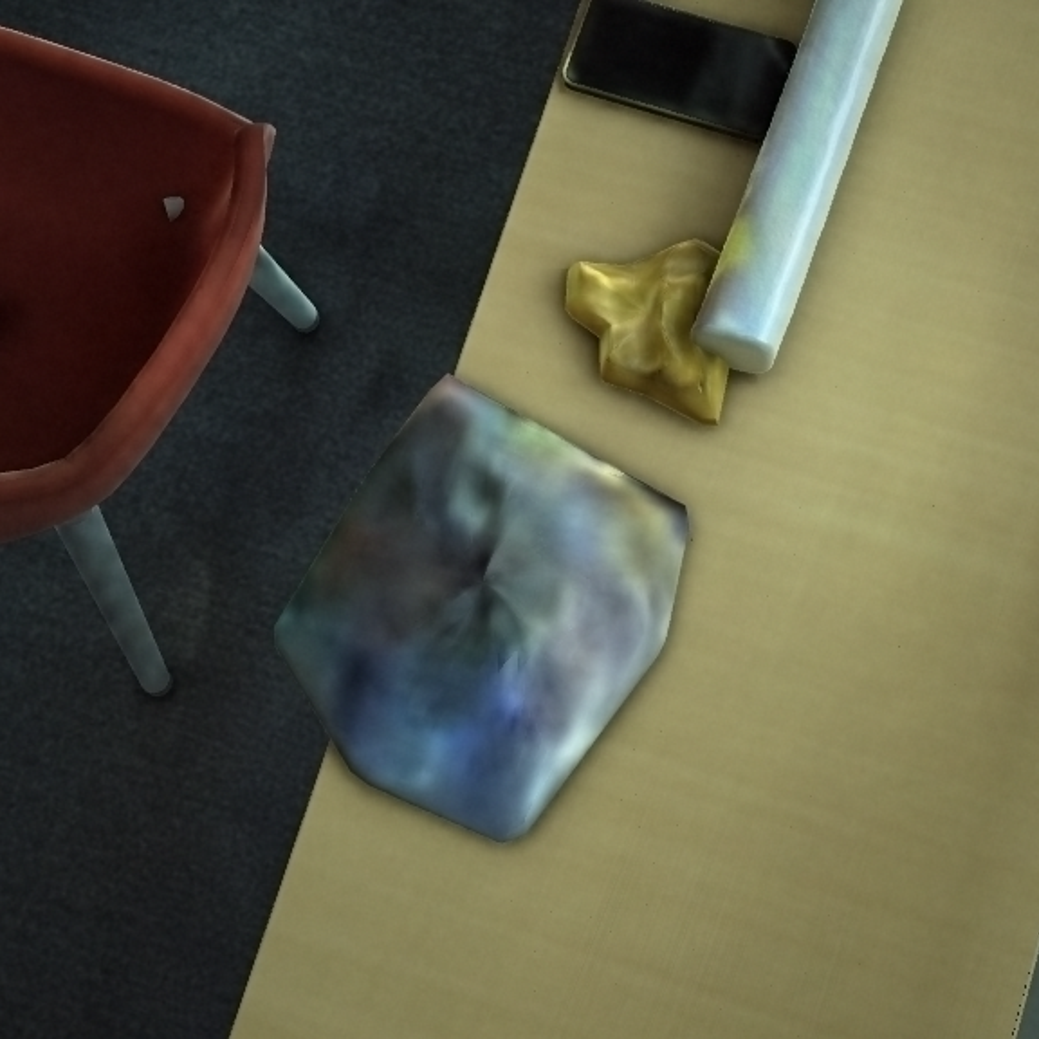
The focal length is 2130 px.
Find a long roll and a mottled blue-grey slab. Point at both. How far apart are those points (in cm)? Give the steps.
Long roll: at (836, 44), depth ≈ 138.8 cm
Mottled blue-grey slab: at (394, 632), depth ≈ 136.1 cm
Offset across the image ≈ 47.8 cm
Depth offset = 138.8 − 136.1 = 2.7 cm
Straight-line distance = √(offset across the image² + depth offset²) = √(47.8² + 2.7²) = 47.9 cm
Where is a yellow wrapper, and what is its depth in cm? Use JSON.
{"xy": [661, 354], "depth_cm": 138.2}
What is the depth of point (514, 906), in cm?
133.0
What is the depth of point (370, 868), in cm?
134.4
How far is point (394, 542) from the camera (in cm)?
137.4
